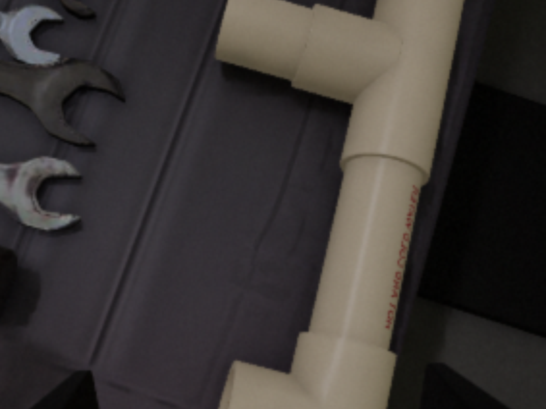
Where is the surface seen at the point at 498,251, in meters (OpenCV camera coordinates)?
(0.186, 0.041, 0.552)

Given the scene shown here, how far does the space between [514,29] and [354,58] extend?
1.303 ft

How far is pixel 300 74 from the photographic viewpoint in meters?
0.285

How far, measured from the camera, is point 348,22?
11.14 inches

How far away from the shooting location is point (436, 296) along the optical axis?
1.749 feet

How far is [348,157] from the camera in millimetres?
278

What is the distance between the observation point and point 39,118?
0.281 meters

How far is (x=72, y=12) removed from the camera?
0.299 meters

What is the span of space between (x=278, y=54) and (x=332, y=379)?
0.136 metres

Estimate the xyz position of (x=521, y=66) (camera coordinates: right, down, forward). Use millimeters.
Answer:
(221, -121, 611)

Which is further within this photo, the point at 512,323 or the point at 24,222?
the point at 512,323

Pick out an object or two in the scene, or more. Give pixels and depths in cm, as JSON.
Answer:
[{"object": "large rusty silver spanner", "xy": [16, 190], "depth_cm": 27.1}, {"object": "large brown grey spanner", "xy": [60, 80], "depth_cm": 28.7}]

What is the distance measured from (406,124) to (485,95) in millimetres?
347

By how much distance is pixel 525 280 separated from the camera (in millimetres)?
549

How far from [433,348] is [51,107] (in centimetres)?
36.9

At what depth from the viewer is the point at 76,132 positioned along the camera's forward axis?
0.282 m
